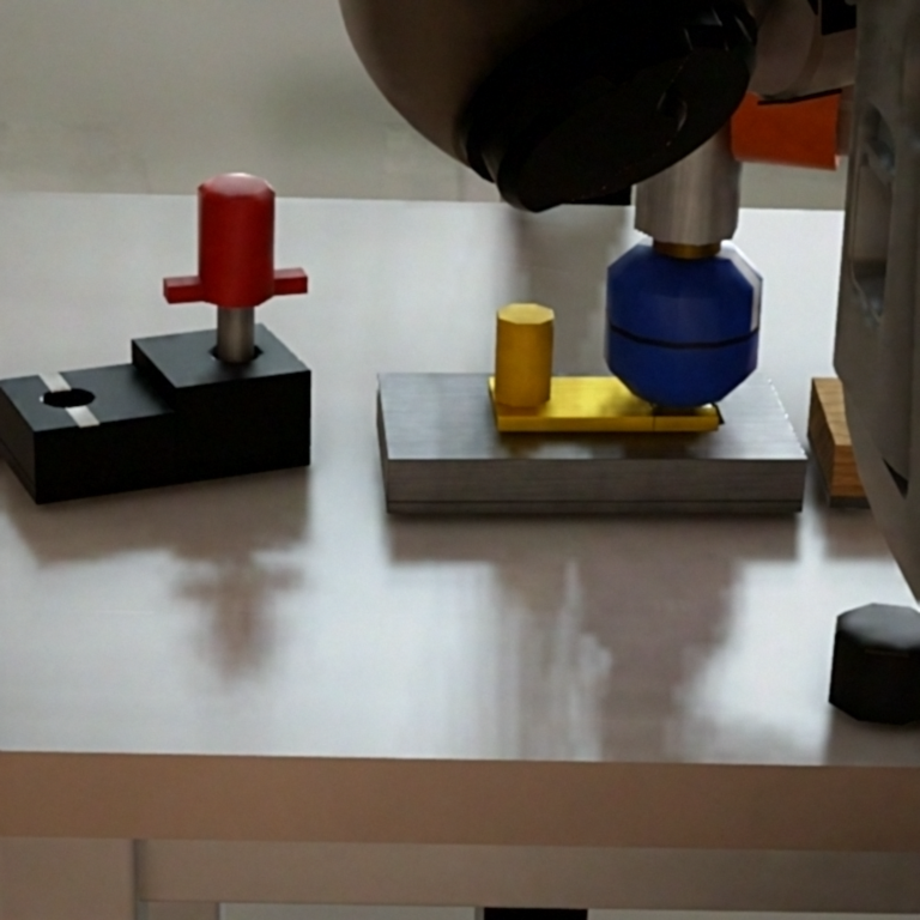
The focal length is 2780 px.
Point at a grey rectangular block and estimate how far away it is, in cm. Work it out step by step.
Position in the image: (454, 467)
Edges: (376, 409), (782, 408)
Apparent span = sqrt((782 - 376)^2 + (409 - 408)^2) = 406 px
Actual span ≈ 12.7 cm
Depth = focal length * actual span / apparent span = 2780 * 12.7 / 406 = 87.0 cm
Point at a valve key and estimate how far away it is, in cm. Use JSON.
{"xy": [250, 247], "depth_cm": 83.8}
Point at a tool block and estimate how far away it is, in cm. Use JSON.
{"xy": [122, 436], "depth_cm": 83.5}
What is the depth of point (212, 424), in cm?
84.6
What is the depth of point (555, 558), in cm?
81.0
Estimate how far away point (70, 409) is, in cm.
83.9
